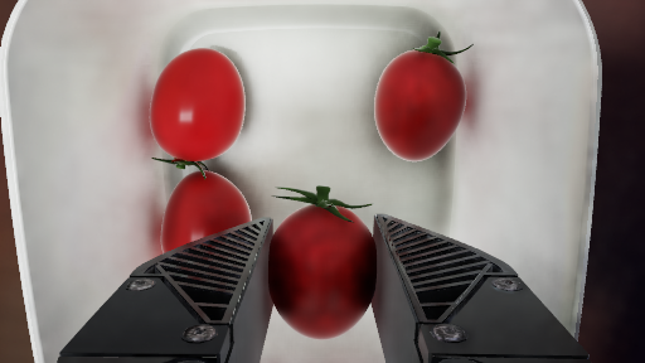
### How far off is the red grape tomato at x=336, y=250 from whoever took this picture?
5.0 inches.

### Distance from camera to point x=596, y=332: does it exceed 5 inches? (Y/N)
Y.

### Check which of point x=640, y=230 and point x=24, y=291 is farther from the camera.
Point x=640, y=230.

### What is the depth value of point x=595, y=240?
8.0 inches.

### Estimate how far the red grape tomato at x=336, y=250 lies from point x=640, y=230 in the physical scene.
5.5 inches.

